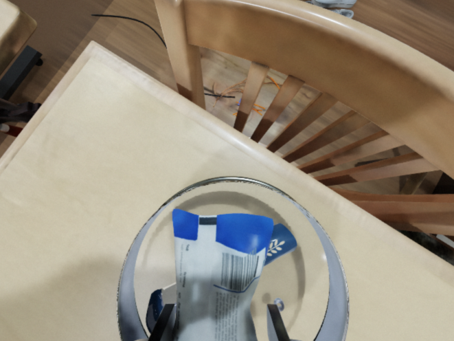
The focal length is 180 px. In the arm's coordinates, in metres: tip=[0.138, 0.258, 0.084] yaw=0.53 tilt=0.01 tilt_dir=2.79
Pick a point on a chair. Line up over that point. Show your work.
Chair: at (211, 10)
Going straight down, the gripper lands at: (221, 282)
Gap right in the picture ≈ -0.010 m
Gap up in the picture ≈ 0.264 m
Picture right, in the arm's axes = (cos(yaw), sin(yaw)) = (cos(0.53), sin(0.53)) = (0.863, 0.506)
Picture up, in the arm's axes = (-sin(yaw), cos(yaw)) = (-0.506, 0.863)
Move = gap right × picture right + gap up × picture up = -0.010 × (0.863, 0.506) + 0.264 × (-0.506, 0.863) = (-0.142, 0.223) m
Goal = tip + move = (0.138, 0.258) + (-0.142, 0.223) = (-0.004, 0.481) m
Length of the move = √((-0.142)² + 0.223²) = 0.264 m
Lined up to begin with (within 0.02 m)? 0.264 ≥ 0.02, so no
